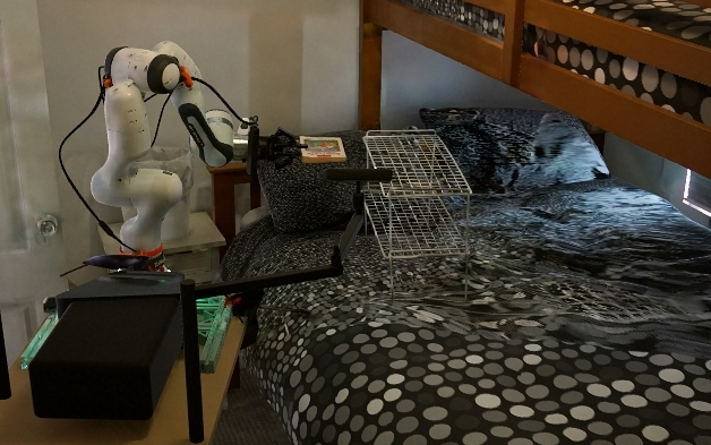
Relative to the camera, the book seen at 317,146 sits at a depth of 321 centimetres.
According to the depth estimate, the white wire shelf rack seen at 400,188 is 284 centimetres from the camera.
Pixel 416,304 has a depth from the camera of 295 centimetres.
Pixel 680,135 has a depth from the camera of 214 centimetres.
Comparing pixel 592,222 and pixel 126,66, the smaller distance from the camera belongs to pixel 126,66.
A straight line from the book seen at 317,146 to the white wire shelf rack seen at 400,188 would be 47 centimetres long.
